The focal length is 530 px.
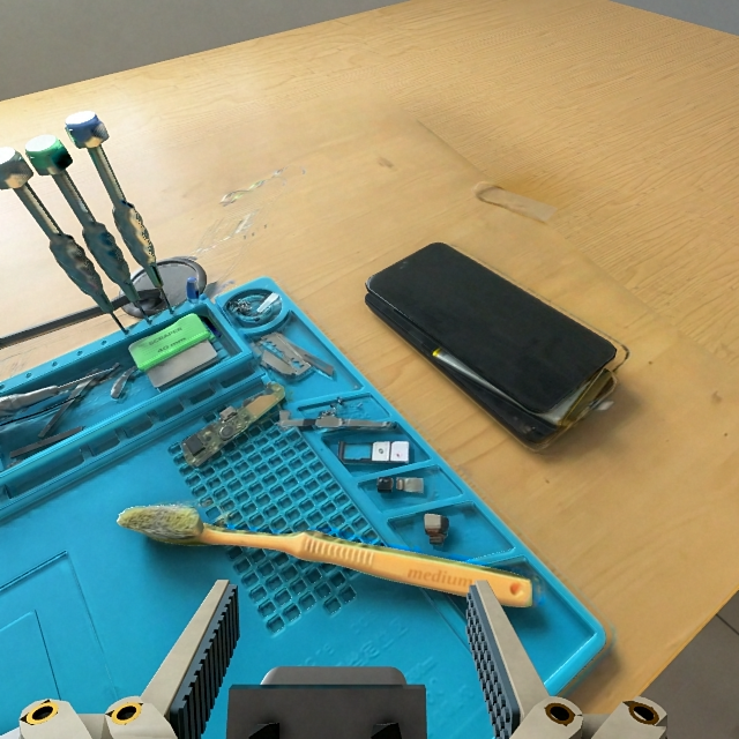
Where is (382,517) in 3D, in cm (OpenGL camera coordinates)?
(0.6, -7.2, -26.0)

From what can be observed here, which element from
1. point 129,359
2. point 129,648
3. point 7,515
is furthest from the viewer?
point 129,359

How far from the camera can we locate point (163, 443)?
0.971 feet

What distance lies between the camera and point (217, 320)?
349mm

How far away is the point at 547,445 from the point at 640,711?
17.9 cm

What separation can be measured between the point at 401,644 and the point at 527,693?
0.351ft

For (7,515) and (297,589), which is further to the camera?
(7,515)

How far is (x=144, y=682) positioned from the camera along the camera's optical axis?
21.9 cm

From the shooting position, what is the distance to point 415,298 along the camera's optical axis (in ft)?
1.154

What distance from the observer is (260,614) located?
0.235 metres

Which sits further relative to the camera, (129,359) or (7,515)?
(129,359)

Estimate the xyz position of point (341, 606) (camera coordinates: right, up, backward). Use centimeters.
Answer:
(-1.3, -10.5, -23.7)

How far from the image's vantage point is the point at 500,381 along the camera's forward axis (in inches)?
11.94

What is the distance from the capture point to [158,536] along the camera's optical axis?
9.96 inches

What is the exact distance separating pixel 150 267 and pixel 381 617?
234mm

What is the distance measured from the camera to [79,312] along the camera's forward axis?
0.346 metres

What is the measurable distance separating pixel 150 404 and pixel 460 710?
217mm
